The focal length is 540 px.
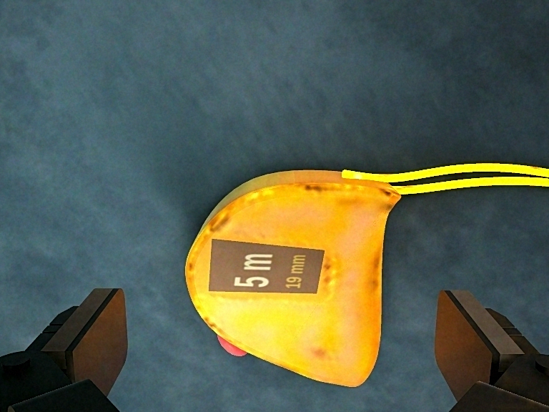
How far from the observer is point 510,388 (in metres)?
0.096

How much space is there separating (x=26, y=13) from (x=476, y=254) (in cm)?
19.0

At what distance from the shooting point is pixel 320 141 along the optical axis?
20.2 cm

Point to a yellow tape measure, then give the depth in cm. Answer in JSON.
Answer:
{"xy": [298, 296], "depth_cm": 18.3}

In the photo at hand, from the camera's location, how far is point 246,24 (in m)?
0.192

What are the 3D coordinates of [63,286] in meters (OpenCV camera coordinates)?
(-0.084, 0.032, 0.216)

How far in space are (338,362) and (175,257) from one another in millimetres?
74

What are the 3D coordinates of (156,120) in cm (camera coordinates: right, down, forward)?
(-4.4, -3.2, 20.1)

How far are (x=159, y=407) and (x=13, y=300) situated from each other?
74 millimetres

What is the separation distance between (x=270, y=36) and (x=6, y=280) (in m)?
0.141

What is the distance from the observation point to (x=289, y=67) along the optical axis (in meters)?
0.196

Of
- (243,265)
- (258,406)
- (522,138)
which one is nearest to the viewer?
(243,265)

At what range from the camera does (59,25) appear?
193 millimetres

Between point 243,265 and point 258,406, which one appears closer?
point 243,265

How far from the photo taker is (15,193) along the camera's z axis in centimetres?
20.8

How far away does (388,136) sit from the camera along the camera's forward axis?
0.660 feet

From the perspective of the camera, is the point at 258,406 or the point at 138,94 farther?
the point at 258,406

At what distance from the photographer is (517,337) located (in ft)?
0.409
